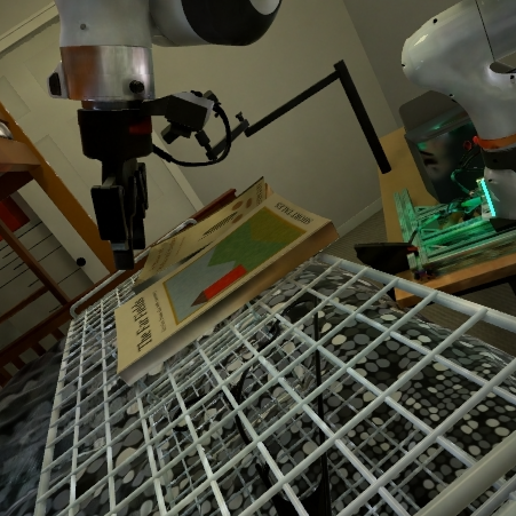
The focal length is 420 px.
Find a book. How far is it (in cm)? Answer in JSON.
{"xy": [157, 324], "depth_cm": 32.6}
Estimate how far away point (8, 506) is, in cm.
97.9
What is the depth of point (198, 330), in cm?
29.9
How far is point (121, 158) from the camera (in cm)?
42.1
